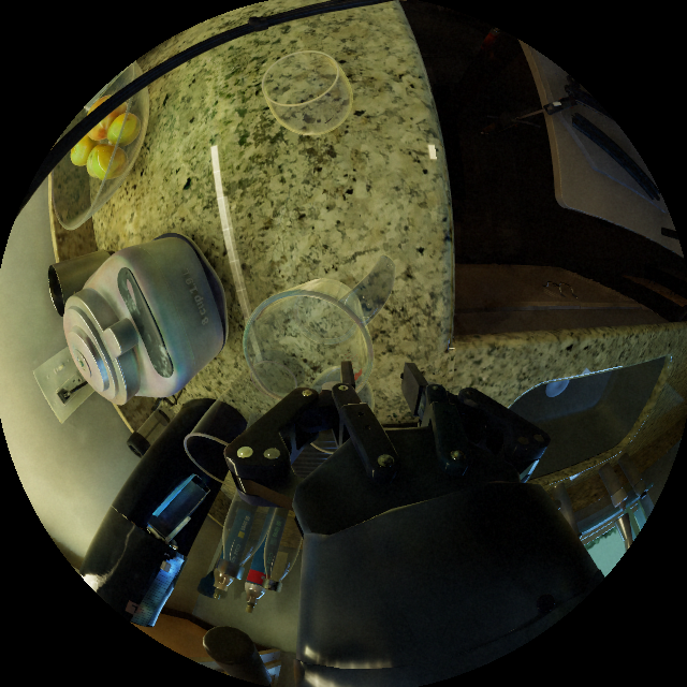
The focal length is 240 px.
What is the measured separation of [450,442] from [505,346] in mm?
293

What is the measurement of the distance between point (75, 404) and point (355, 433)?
1.815ft

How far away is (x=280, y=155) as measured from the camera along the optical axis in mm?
217

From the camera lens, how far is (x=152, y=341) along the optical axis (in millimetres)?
205

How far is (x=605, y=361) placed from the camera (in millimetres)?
272

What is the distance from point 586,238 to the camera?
2.725 feet

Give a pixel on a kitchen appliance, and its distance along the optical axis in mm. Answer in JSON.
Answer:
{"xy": [180, 303], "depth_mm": 222}

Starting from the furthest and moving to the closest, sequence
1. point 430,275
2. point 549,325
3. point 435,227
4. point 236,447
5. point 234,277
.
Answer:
point 549,325
point 234,277
point 430,275
point 435,227
point 236,447

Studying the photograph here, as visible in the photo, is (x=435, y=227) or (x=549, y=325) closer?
(x=435, y=227)

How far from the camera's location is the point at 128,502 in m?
0.19

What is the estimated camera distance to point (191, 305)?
0.785 feet

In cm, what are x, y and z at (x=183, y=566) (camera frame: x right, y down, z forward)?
(-23.1, 32.0, 18.4)

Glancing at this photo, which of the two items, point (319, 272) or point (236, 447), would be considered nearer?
point (236, 447)

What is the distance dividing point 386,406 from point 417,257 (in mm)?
226

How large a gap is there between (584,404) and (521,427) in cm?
103.2

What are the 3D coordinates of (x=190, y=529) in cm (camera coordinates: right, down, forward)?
(-25.6, 31.2, 26.2)

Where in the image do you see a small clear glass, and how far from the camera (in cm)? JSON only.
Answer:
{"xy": [302, 100], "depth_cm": 17.5}

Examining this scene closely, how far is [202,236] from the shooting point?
27.2 cm

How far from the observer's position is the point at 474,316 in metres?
0.44
